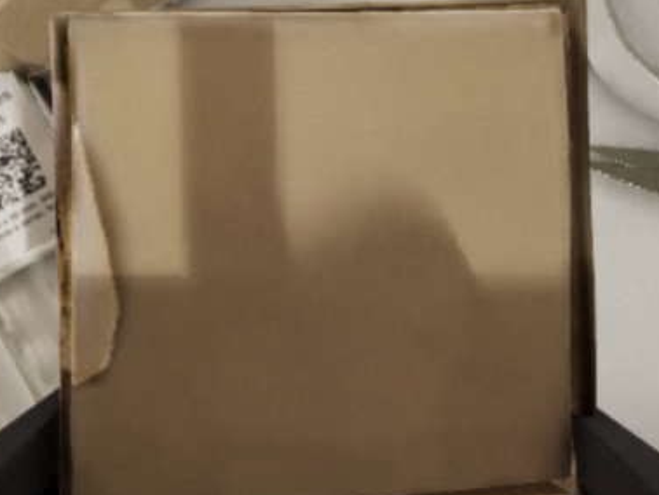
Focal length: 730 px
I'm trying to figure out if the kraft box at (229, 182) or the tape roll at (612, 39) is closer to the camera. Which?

The kraft box, it seems.

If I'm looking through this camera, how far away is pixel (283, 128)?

Somewhere near 11.0 cm.

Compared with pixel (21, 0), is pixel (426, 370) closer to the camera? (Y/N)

Y

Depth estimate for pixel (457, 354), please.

11.2 cm.

